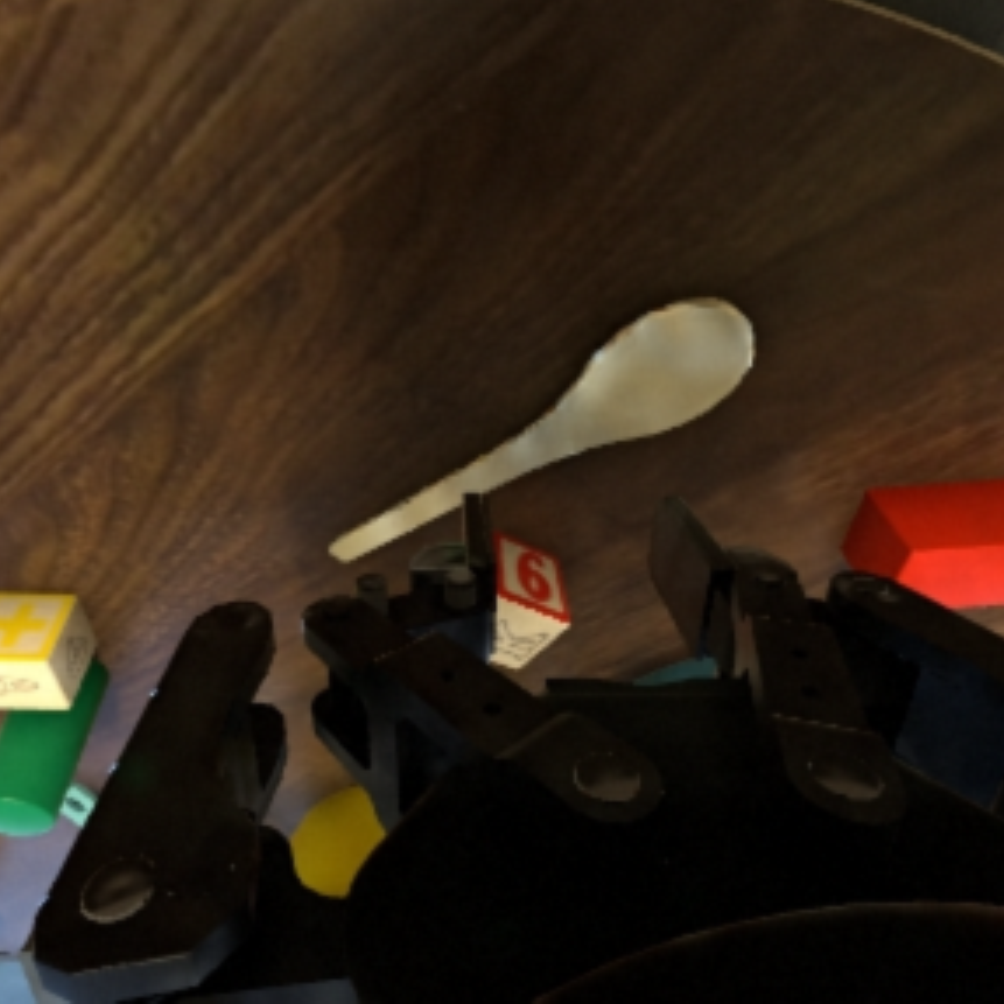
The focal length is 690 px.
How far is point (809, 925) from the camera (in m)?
0.043
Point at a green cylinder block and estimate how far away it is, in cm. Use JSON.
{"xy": [50, 760], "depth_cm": 24.1}
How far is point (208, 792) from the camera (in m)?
0.081
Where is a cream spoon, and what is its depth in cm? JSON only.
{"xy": [669, 369], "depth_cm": 18.9}
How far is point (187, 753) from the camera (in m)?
0.087
